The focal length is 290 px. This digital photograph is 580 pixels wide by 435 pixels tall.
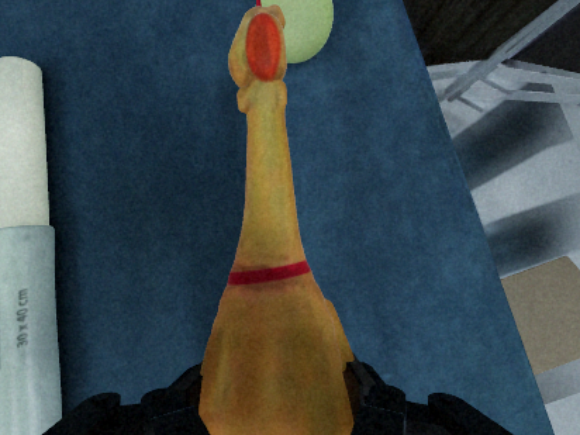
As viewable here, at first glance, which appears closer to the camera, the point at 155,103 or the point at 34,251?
the point at 34,251

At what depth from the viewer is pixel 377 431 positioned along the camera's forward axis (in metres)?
0.07

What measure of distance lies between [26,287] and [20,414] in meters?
0.10

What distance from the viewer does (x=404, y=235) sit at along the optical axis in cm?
27.3

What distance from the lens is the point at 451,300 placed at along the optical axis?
27.1cm

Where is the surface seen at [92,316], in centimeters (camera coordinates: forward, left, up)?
(25.1, 18.2, -9.0)

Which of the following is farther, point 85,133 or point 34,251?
point 85,133

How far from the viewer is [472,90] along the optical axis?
1.00 metres

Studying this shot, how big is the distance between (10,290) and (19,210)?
6.6cm

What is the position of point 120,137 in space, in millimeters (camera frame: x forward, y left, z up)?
(266, 164, 78)

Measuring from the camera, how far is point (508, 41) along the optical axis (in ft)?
2.59

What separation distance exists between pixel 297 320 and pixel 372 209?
0.596 feet

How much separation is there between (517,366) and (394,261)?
14.2 centimetres

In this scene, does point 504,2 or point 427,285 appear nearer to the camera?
point 427,285

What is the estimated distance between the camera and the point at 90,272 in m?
0.25

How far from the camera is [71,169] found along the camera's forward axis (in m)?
0.26

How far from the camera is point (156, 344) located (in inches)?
9.94
